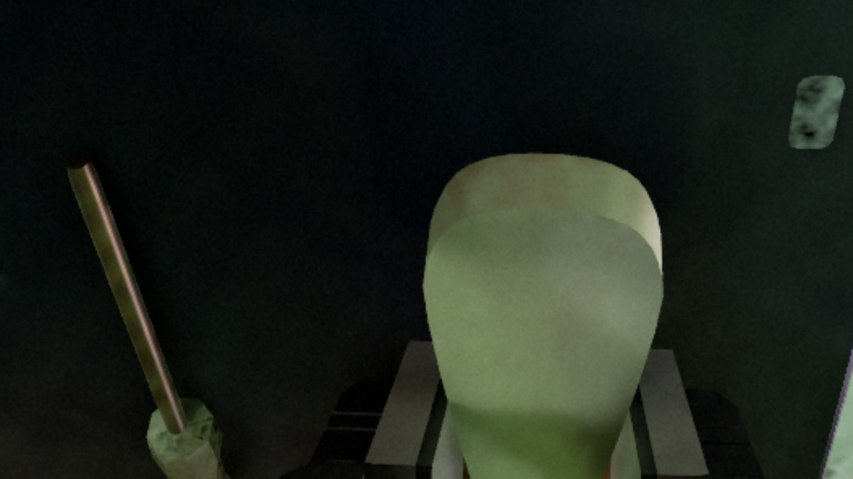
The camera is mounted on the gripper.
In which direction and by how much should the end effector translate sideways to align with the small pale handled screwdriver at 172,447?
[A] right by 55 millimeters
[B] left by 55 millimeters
[B]

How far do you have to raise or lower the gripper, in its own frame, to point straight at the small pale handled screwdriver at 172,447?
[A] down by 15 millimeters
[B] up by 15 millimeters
[A]

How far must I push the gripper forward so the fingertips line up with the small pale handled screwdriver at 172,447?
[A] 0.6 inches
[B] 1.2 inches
[B]

